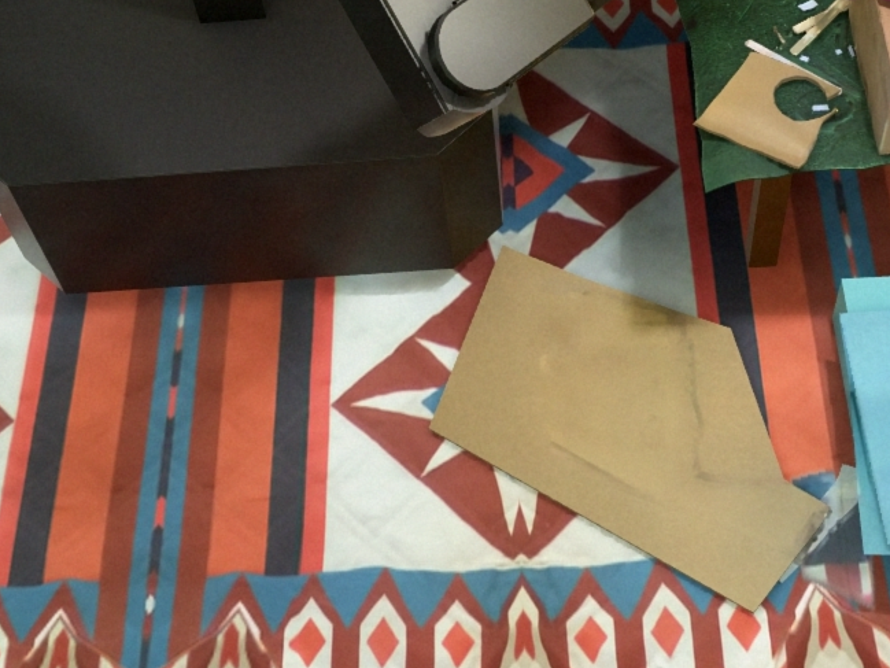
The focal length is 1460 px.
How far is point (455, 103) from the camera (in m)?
1.255
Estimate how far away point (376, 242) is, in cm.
172.5
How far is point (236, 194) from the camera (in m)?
1.647
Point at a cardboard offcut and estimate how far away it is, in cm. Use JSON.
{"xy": [776, 133], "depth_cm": 151.8}
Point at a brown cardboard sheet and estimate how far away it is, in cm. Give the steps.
Location: (610, 421)
Endpoints: (473, 318), (824, 518)
Apparent span = sqrt((824 - 473)^2 + (518 - 318)^2) = 404 px
True span ≈ 47.6 cm
Depth = focal length * true span / apparent span = 1460 * 47.6 / 404 = 172.0 cm
